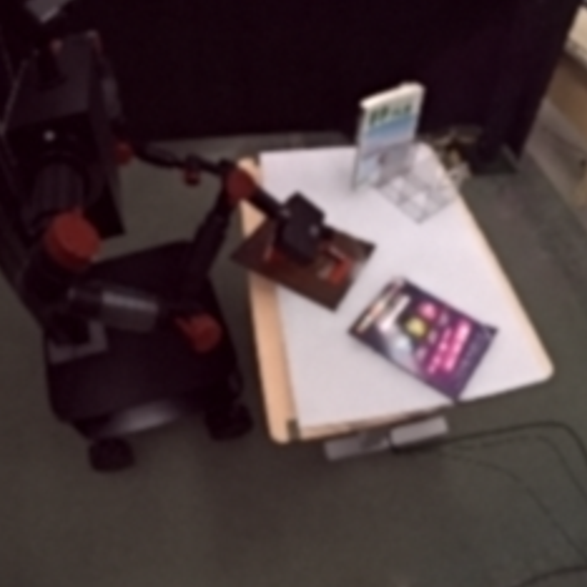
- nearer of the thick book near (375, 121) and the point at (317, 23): thick book near (375, 121)
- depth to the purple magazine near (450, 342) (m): 0.87
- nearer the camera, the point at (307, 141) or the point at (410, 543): point at (410, 543)
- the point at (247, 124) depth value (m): 2.11
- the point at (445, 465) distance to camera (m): 1.38
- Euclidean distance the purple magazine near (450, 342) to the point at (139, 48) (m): 1.73
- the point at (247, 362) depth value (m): 1.62
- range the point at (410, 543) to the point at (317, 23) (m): 2.00
